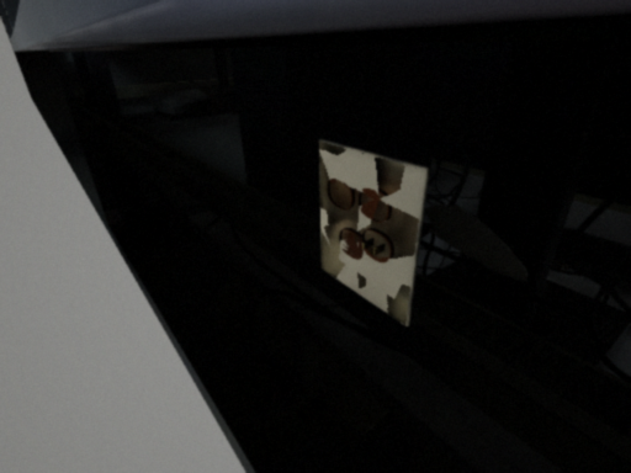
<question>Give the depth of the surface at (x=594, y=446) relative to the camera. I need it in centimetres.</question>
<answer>The surface at (x=594, y=446) sits about 21.7 cm away.</answer>
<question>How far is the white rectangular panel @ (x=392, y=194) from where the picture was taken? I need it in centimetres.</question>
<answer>Somewhere near 26.5 cm.</answer>
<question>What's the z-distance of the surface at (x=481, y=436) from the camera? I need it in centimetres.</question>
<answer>The surface at (x=481, y=436) sits about 35.6 cm away.</answer>
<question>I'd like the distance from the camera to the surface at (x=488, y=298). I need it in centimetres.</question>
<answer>41.7 cm, roughly.</answer>
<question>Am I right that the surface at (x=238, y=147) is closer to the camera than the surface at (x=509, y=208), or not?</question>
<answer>no</answer>
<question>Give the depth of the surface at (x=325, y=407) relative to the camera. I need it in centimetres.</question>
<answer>I'd say 117.1 cm.</answer>
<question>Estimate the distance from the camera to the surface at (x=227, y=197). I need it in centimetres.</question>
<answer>The surface at (x=227, y=197) sits about 56.9 cm away.</answer>
